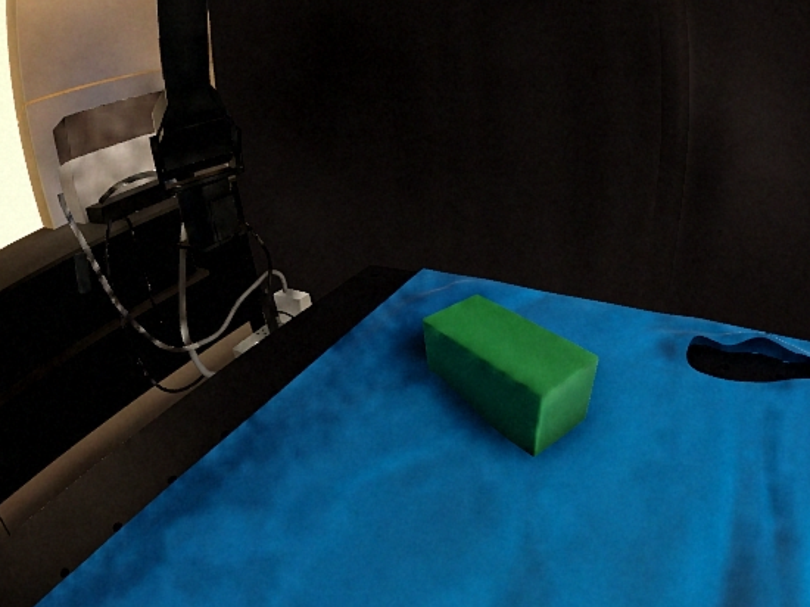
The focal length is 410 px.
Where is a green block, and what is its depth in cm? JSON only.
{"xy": [541, 370], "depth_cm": 11.8}
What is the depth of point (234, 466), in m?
0.125
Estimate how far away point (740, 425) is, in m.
0.115
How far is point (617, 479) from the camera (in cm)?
10.9
